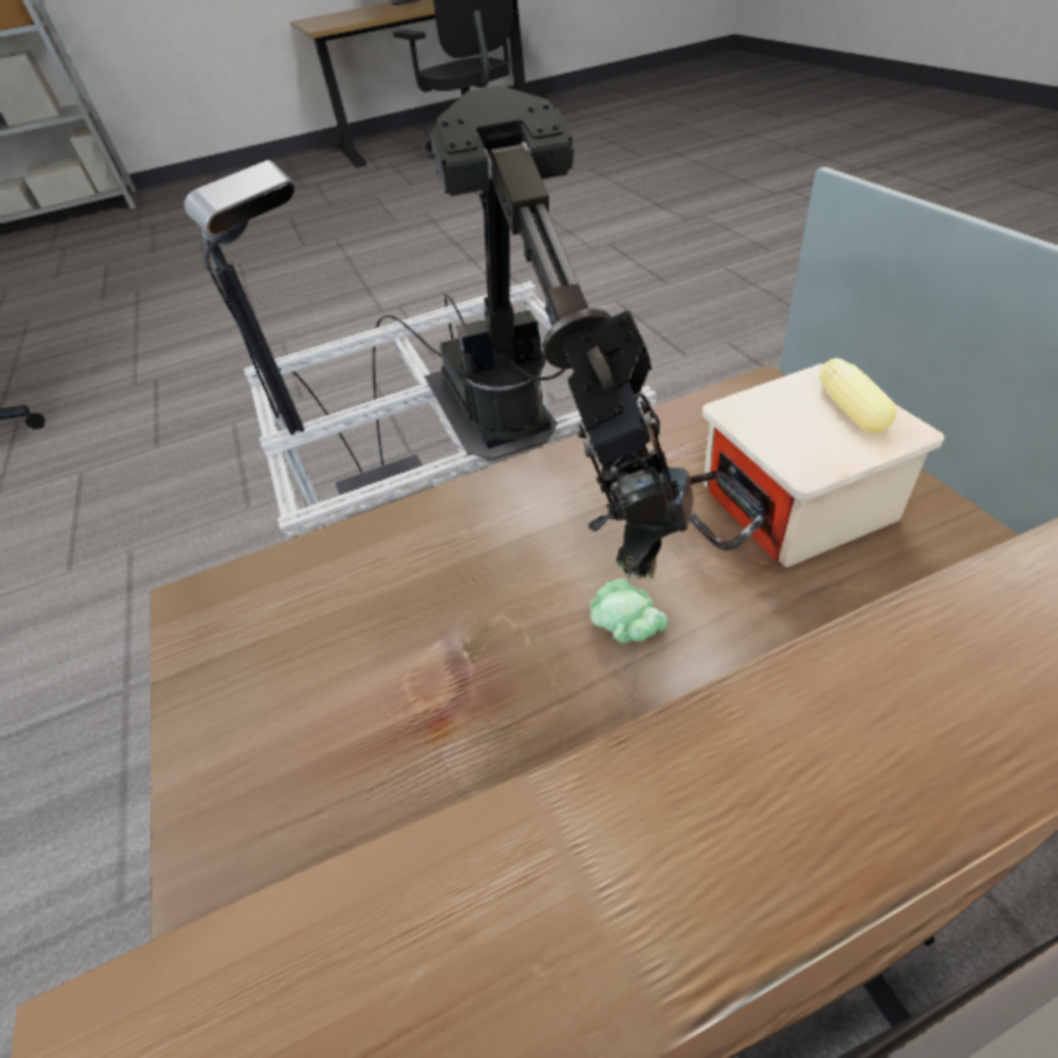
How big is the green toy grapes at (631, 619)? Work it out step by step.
Real size: about 6.0 cm
Opposite edges: (601, 588), (648, 636)
Size in the image = sqrt((648 - 601)^2 + (636 - 588)^2) = 67 px
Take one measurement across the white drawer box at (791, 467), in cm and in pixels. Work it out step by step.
Real size: about 20.9 cm
Opposite edges: (707, 421), (892, 523)
Size in the image = sqrt((892 - 707)^2 + (523 - 421)^2) = 211 px
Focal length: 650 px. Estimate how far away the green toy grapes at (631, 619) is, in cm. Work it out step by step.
Distance = focal length * real size / size in the image = 650 * 6.0 / 67 = 58.2 cm
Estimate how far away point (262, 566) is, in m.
0.701
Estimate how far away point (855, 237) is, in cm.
117.1
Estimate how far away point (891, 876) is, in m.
0.317
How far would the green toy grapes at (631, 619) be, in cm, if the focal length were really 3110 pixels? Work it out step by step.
Distance = focal length * real size / size in the image = 3110 * 6.0 / 67 = 278.5 cm
